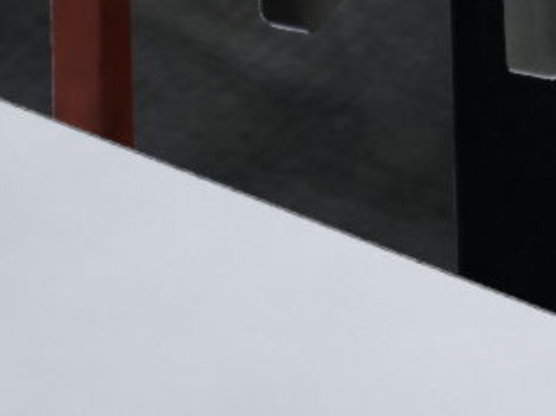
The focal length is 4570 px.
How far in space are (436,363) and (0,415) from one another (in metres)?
0.065

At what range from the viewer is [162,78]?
225.5 cm

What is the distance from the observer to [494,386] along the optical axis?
673mm

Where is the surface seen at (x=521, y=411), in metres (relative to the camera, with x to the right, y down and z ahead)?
(0.035, 0.030, 0.668)

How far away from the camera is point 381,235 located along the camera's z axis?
2.141 metres

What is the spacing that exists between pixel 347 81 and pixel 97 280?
155.0 cm

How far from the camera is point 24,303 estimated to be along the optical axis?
694 millimetres

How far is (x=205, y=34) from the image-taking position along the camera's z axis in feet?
7.493

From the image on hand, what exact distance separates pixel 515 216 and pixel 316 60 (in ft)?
3.802

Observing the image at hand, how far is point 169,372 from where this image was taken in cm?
67.9

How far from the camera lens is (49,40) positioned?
2286 millimetres

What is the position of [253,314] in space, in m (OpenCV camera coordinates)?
(-0.004, 0.016, 0.690)

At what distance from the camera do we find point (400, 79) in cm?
224.5

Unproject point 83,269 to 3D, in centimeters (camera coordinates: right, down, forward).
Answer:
(-3.0, 0.9, 70.1)

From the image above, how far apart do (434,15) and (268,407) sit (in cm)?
162.5

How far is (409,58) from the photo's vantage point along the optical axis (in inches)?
88.95
